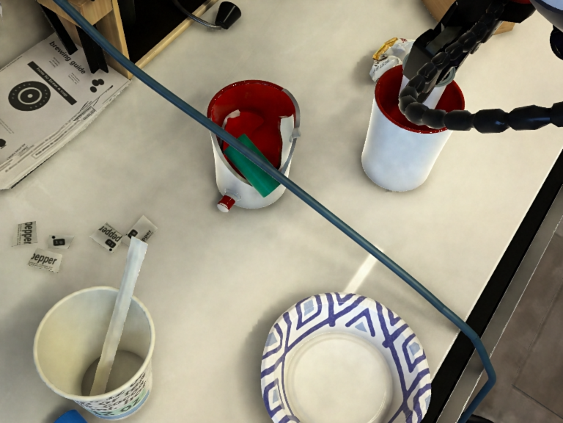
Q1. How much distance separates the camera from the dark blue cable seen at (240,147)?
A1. 0.577 m.

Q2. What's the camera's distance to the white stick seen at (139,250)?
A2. 0.473 m.

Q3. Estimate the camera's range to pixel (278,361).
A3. 0.562 m.

